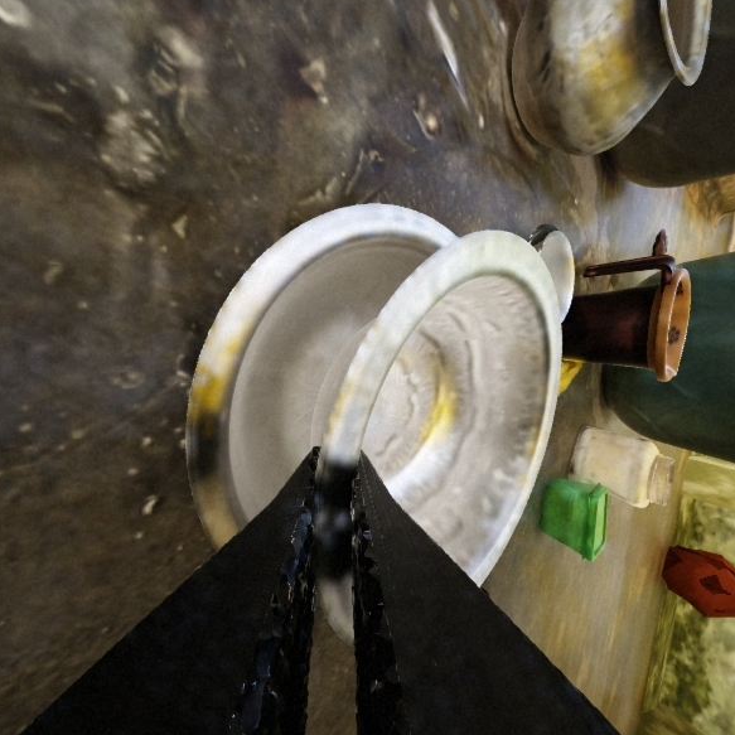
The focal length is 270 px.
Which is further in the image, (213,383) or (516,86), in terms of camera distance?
(516,86)

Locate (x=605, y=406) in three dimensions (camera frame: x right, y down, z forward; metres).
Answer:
(0.552, 0.095, 0.660)

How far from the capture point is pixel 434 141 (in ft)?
0.82

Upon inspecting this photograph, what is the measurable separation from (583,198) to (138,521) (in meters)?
0.67

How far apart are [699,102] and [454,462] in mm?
547

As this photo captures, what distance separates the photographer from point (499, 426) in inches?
7.25

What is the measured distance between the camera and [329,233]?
0.12 m

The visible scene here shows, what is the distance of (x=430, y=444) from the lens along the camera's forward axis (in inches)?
7.76

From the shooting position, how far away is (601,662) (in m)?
0.99

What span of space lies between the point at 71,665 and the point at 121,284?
0.660 ft

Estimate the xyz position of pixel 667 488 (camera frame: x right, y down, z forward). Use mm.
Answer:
(538, 222, 512)

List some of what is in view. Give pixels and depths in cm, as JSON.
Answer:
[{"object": "green plastic container", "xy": [590, 554], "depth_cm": 43.3}, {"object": "brown plastic mug", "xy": [620, 332], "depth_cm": 37.5}, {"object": "white plastic jar", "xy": [652, 475], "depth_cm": 47.9}, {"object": "silver pot", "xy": [607, 38], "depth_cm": 23.1}]

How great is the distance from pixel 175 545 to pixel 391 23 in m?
0.40

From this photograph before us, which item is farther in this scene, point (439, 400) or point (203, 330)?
point (439, 400)

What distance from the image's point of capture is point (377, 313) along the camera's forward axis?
20.9cm

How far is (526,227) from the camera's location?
0.36 metres

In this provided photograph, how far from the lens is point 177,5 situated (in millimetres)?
134

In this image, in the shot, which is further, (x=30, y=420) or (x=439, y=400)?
(x=439, y=400)
